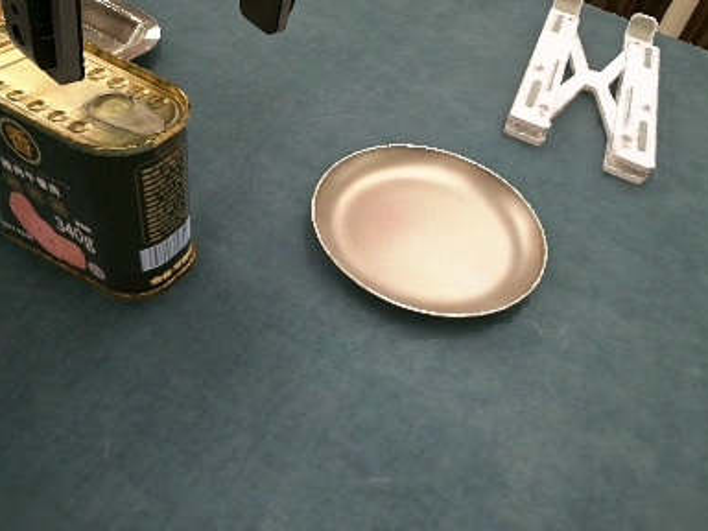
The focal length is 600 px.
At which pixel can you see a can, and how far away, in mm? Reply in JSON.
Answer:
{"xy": [74, 185], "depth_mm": 244}

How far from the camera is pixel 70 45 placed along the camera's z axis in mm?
189

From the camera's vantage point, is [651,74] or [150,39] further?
[651,74]

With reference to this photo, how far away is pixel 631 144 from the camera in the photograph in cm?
43.2

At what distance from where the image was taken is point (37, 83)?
24.8cm

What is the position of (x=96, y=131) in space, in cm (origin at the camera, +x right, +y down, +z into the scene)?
(-9.7, -5.1, 23.4)

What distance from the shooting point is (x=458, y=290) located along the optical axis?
325 mm

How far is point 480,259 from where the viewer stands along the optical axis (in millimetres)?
344

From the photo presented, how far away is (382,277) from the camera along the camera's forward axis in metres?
0.322

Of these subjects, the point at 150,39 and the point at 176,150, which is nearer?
the point at 176,150

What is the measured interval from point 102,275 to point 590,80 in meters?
0.424

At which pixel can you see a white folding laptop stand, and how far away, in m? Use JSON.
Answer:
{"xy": [624, 118], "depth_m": 0.455}

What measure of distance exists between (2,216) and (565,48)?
45.4cm

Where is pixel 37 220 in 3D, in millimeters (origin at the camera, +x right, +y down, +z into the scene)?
(-141, -20, 278)

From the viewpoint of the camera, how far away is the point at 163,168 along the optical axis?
24.6 centimetres

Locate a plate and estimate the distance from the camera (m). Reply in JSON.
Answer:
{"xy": [423, 207], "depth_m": 0.367}

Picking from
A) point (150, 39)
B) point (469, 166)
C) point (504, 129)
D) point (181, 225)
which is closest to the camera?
point (181, 225)

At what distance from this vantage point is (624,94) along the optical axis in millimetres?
482

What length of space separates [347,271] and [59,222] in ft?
0.436
